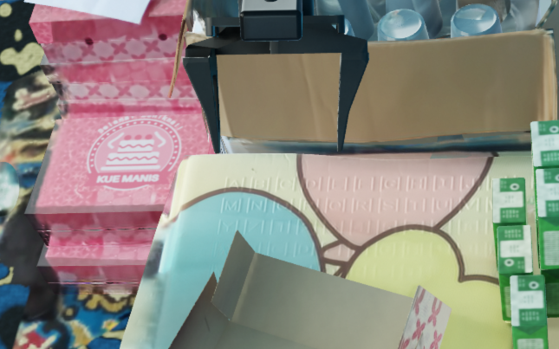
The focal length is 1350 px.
[request] Checking: how far is the drink carton at pixel 545,158 from my camera right now (feet)?
[reply] 3.6 feet
[request] Checking: how far is the surface at 342,68 from my camera right now (feet)?
[reply] 3.2 feet
[request] Checking: how far is the surface at 477,129 from my camera right now (feet)?
[reply] 4.1 feet
[request] Checking: how far is the surface at 114,123 from my camera right now (feet)?
[reply] 5.3 feet
